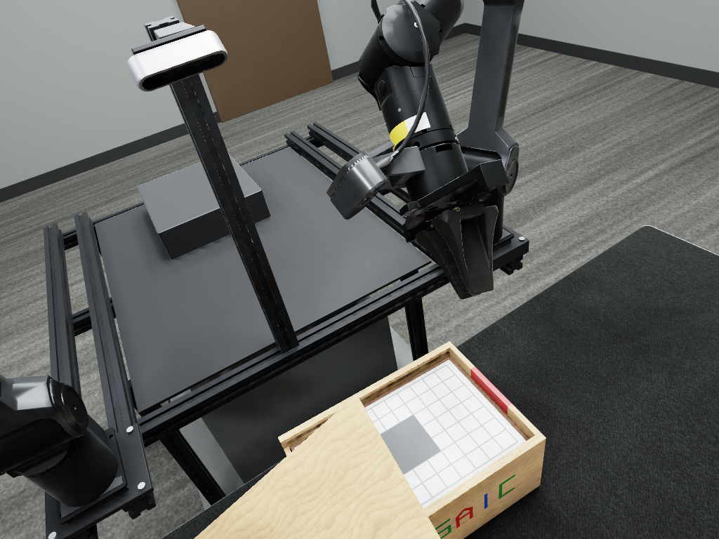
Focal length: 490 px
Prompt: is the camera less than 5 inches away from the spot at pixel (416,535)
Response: nope

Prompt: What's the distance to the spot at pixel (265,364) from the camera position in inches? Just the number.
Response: 30.2

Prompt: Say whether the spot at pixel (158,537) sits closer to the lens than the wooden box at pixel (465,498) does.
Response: nope

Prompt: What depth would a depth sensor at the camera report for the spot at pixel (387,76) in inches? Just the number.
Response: 17.2

